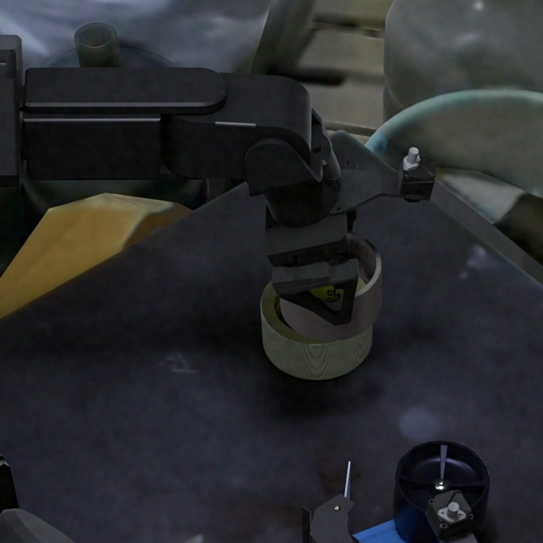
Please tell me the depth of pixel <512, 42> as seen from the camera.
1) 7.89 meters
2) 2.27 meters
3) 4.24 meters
2
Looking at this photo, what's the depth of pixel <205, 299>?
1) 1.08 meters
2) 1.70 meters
2
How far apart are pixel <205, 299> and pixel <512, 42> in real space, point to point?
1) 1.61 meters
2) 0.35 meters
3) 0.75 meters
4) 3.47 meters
3
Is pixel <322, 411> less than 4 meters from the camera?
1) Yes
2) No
1
